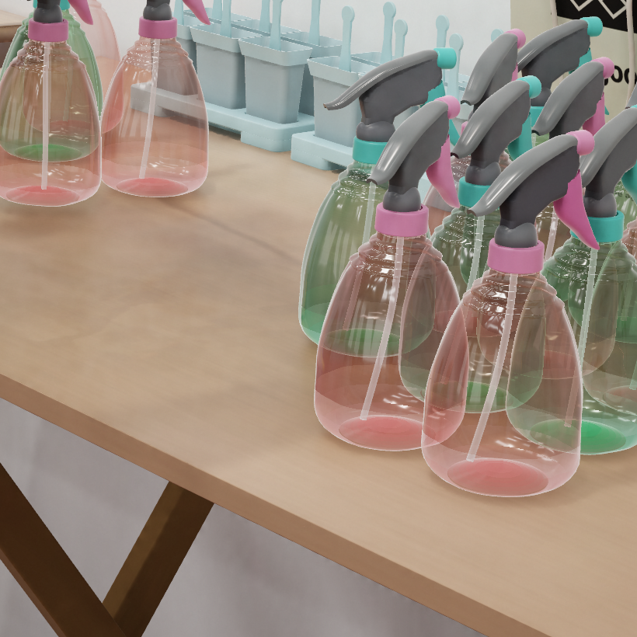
Input: From the camera, how far is the light blue popsicle mold at [319, 157] in m? Just the number.
Output: 2.00
Input: What is the distance between the camera and the spot at [232, 73] in m? Just the number.
Output: 2.10
Input: What's the length of the vector from the light blue popsicle mold at [319, 157] to the pink spray bottle at [158, 157] in m? Just the number.
Output: 0.18
Input: The spot at [308, 572] is further than the pink spray bottle at [158, 157] by how much in m? Just the number.
Output: 0.44
Input: In this picture, how far from the camera is the spot at [60, 40] in m? Just the number.
Output: 1.80
Input: What is the true 3D distance from the spot at [476, 635] to the spot at [60, 40] in m? Just the number.
Output: 0.69
Input: The spot at [203, 424] and the spot at [287, 50]: which is further from the camera?
Output: spot at [287, 50]
